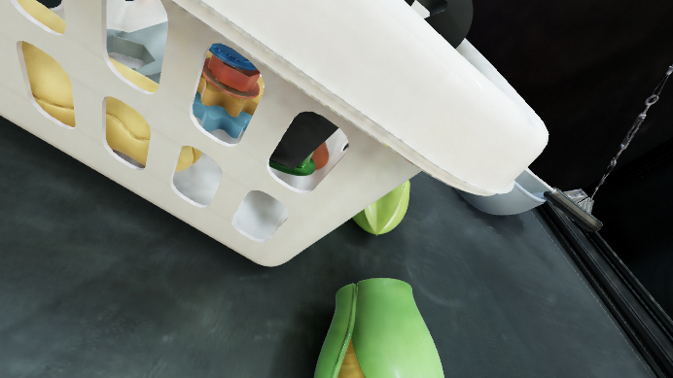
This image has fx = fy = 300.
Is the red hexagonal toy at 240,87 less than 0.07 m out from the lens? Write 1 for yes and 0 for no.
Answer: 0
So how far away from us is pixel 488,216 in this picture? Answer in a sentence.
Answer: Seen from the camera, pixel 488,216 lies at a depth of 0.352 m.
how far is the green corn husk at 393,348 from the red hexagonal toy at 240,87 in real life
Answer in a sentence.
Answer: The vector from the red hexagonal toy at 240,87 to the green corn husk at 393,348 has a length of 0.145 m.
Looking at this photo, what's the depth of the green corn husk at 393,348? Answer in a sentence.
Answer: The z-distance from the camera to the green corn husk at 393,348 is 0.100 m.
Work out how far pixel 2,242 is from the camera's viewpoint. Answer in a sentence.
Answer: The distance between the camera and pixel 2,242 comes out to 0.090 m.
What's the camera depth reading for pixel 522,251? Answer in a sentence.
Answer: Pixel 522,251 lies at roughly 0.343 m from the camera.
